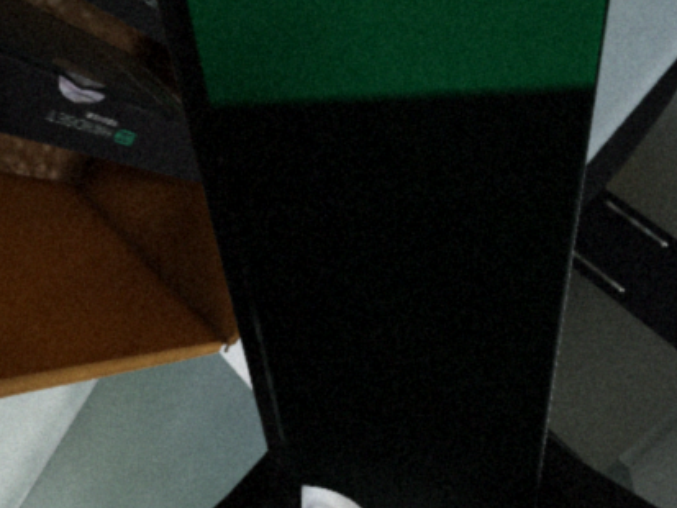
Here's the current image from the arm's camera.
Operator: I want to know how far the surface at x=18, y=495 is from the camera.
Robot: 27.8 in
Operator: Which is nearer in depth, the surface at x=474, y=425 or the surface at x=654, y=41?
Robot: the surface at x=474, y=425
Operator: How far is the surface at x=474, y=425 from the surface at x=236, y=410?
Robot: 19.6 in
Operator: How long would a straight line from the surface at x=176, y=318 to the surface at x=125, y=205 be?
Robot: 4.4 in
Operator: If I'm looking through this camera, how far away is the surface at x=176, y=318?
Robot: 13.7 in
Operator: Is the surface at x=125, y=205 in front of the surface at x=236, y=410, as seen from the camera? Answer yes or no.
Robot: yes
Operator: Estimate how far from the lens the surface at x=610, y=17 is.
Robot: 13.9 in
